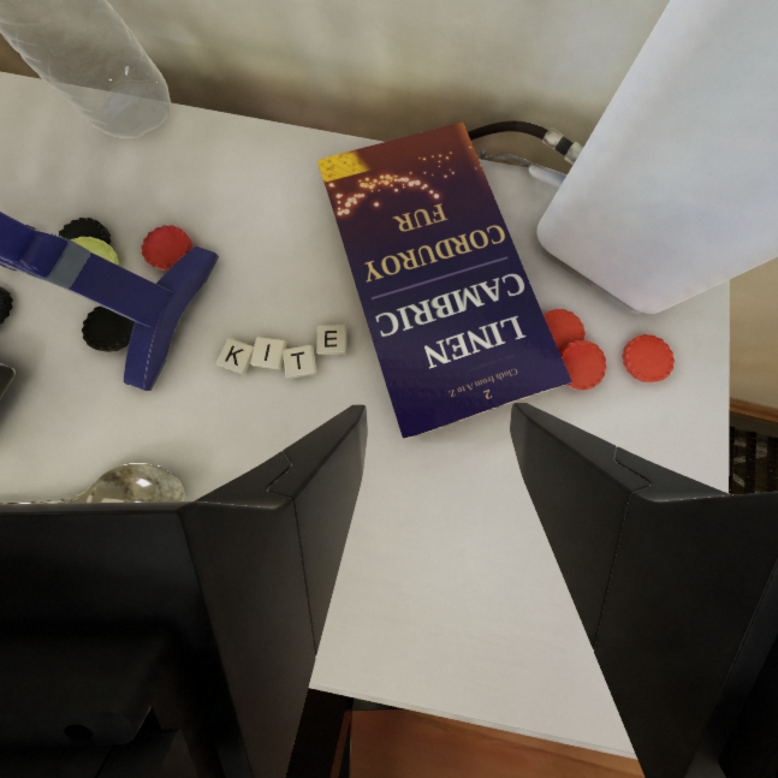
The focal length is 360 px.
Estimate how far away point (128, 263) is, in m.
0.249
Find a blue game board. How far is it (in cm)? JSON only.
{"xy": [183, 278], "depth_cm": 22.8}
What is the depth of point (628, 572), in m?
0.058
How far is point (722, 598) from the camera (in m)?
0.042
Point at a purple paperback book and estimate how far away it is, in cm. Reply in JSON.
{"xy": [451, 358], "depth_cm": 21.0}
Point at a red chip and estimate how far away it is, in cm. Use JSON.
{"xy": [652, 367], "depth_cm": 23.5}
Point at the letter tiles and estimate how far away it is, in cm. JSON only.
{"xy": [242, 358], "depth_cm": 23.1}
